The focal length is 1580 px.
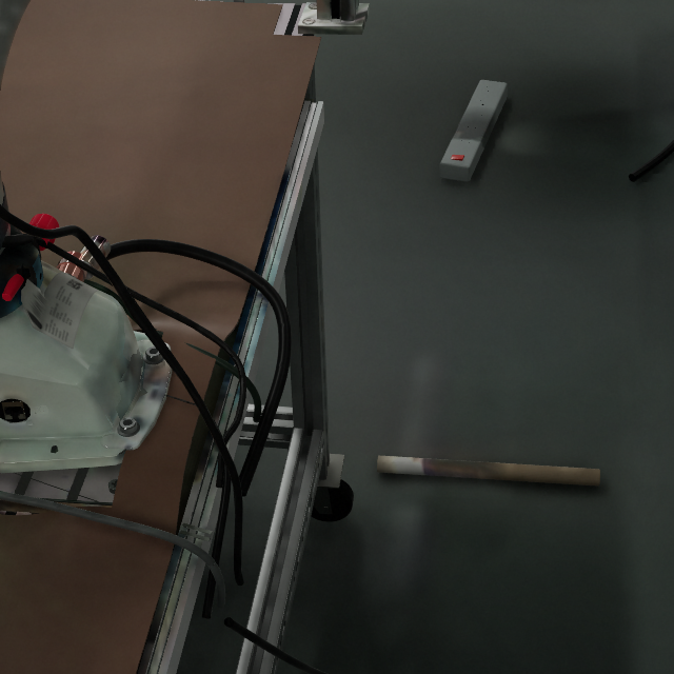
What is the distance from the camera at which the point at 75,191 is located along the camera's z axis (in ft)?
4.742

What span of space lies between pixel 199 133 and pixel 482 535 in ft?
2.703

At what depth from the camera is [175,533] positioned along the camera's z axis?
1.103 m

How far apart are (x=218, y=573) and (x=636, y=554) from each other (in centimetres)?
108.8

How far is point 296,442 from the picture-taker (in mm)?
2002

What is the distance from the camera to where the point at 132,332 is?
1179 millimetres

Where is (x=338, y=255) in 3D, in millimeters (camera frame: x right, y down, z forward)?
(3, -135, 2610)

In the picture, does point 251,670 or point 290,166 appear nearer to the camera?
point 290,166

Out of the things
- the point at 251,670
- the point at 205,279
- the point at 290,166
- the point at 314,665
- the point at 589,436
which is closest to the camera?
the point at 205,279

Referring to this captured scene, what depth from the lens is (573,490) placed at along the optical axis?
217.6cm

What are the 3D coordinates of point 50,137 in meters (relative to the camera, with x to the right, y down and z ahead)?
(-0.276, -0.192, 1.518)

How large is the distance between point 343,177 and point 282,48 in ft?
3.777

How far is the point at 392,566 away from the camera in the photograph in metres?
2.077

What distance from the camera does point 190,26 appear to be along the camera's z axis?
5.518 feet

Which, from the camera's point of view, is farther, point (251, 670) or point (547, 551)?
point (547, 551)

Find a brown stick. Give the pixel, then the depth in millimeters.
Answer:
[573,474], 2169 millimeters

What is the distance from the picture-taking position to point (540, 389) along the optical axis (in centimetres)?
234.0

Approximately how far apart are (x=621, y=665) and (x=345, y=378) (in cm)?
64.3
